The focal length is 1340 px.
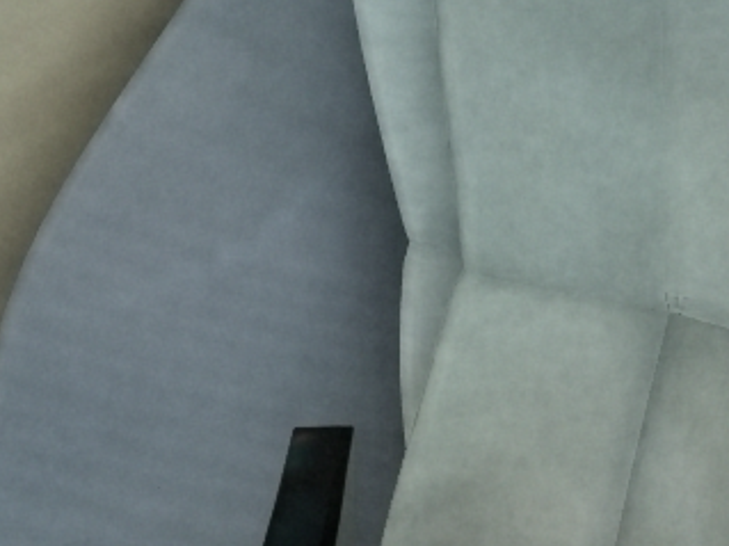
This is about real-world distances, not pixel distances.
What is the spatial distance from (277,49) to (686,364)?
0.081m

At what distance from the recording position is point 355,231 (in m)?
0.195

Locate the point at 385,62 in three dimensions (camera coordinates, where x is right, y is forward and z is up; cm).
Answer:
(0.3, 16.8, 2.6)

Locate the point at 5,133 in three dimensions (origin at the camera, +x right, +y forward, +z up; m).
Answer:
(-0.059, 0.224, 0.023)

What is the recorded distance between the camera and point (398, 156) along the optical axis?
17.3 cm

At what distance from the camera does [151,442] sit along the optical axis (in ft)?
0.672

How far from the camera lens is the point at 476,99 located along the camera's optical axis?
15.7 cm

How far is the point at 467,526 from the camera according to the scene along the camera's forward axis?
0.546 feet

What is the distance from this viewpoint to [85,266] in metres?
0.204

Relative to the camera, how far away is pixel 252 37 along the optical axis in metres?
0.199

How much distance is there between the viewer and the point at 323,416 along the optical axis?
0.200 meters

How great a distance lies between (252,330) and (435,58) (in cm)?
5.5

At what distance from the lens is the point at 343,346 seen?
197mm

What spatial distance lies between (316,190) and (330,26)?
0.024 m

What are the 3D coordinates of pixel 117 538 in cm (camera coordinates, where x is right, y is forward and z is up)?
(-3.8, 21.0, -4.1)
